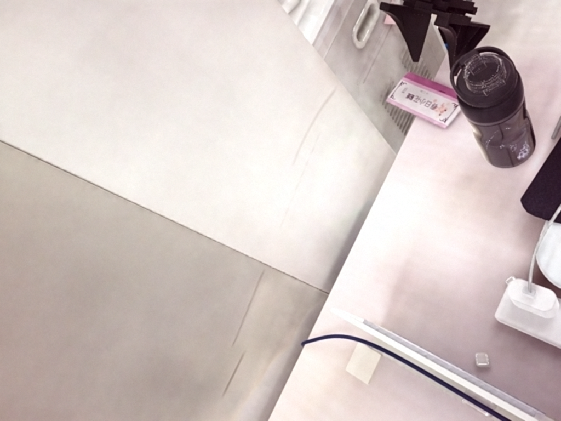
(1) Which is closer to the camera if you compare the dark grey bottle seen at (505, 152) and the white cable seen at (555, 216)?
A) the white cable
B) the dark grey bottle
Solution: A) the white cable
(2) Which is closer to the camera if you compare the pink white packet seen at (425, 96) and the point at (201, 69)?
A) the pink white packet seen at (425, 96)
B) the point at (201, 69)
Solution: B) the point at (201, 69)
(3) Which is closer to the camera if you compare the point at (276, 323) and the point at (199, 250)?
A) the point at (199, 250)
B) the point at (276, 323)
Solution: A) the point at (199, 250)
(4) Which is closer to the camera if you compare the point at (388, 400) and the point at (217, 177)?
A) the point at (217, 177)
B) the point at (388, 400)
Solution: A) the point at (217, 177)
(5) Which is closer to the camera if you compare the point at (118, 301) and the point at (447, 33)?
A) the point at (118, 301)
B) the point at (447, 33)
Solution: A) the point at (118, 301)
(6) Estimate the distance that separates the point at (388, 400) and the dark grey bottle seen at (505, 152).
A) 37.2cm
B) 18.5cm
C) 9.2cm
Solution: A) 37.2cm
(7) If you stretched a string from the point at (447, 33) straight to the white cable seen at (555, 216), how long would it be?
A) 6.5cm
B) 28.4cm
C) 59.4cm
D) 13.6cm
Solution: B) 28.4cm
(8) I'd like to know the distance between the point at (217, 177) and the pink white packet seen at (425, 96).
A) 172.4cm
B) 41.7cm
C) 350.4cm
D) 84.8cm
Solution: B) 41.7cm
